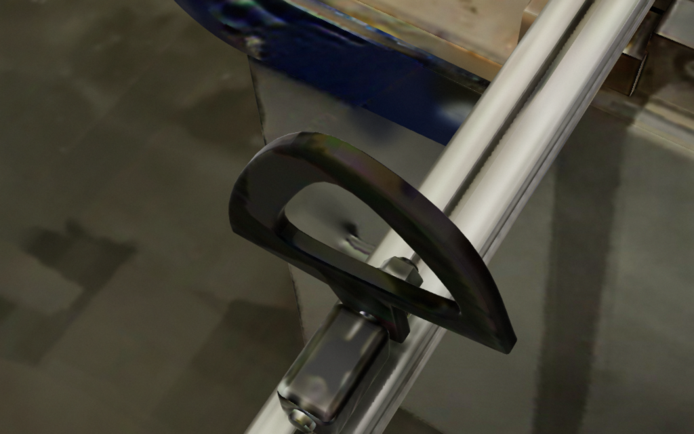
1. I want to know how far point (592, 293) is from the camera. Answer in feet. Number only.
2.5
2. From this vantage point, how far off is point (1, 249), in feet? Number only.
4.8
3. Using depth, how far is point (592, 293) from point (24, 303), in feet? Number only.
3.1
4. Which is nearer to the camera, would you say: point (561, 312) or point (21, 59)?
point (561, 312)
